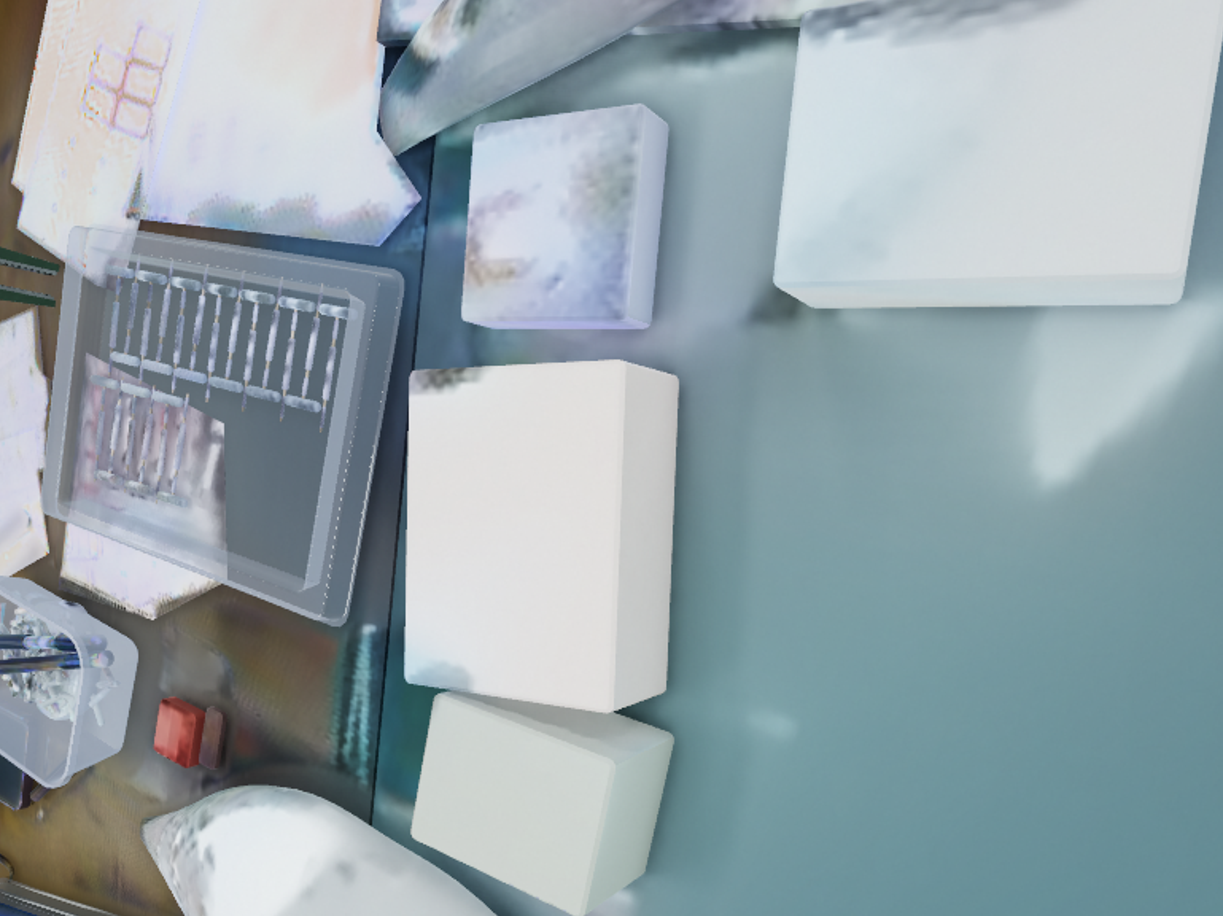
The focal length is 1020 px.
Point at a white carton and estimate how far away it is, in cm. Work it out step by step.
Pixel: (506, 552)
Edges: (538, 702), (544, 364)
Size in pixels = √((544 − 538)² + (702 − 364)²) = 338 px
True size ≈ 16.9 cm
Depth = focal length × true size / size in pixels = 1020 × 16.9 / 338 = 51.0 cm
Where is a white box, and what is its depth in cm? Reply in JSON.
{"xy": [1039, 150], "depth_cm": 39.2}
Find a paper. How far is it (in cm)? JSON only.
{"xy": [66, 177], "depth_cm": 78.5}
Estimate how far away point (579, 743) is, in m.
0.506
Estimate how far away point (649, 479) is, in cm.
51.3
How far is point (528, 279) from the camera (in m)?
0.545
